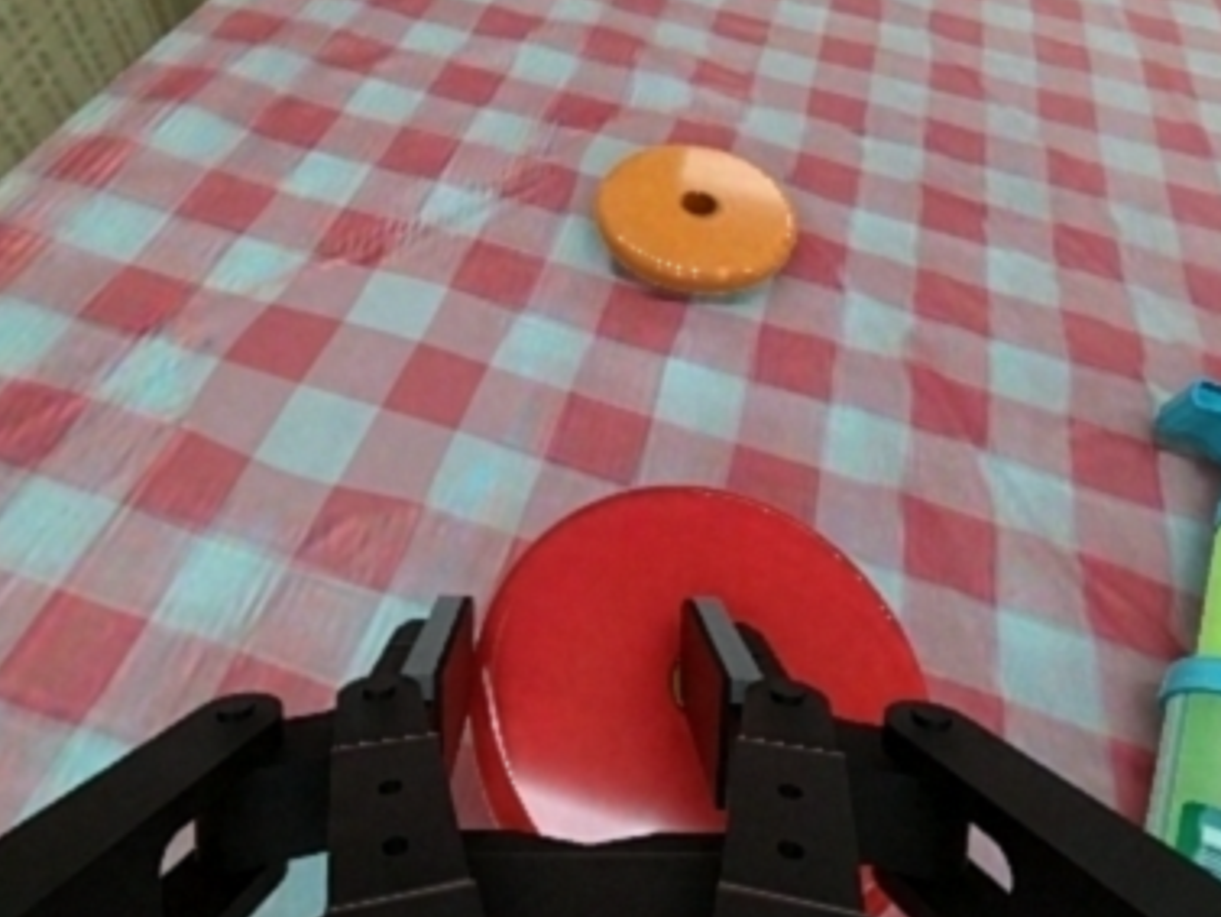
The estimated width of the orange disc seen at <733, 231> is 8.5 cm.
